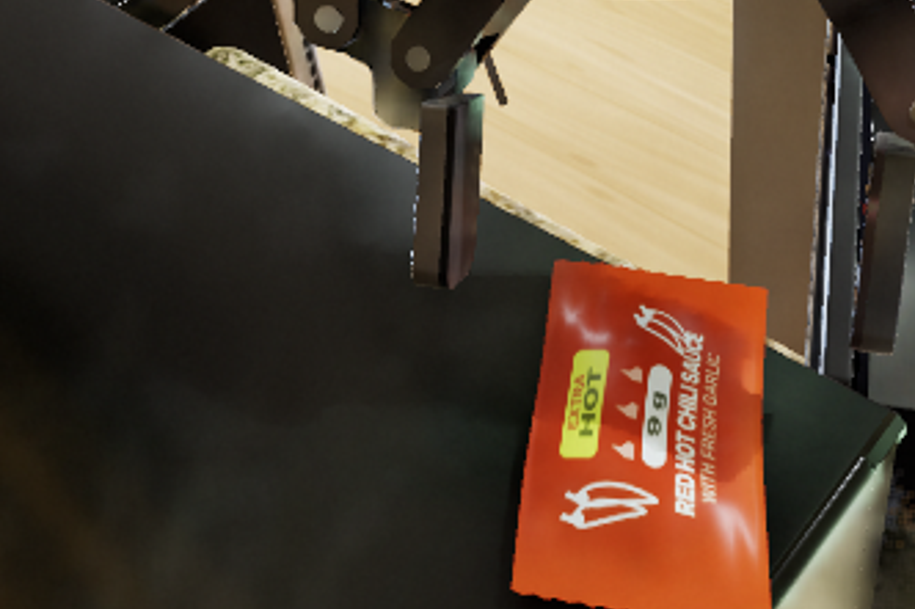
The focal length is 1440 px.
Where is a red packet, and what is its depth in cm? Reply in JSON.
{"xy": [632, 464], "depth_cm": 27.0}
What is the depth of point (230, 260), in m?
0.338
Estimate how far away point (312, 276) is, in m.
0.330
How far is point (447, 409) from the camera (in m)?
0.297
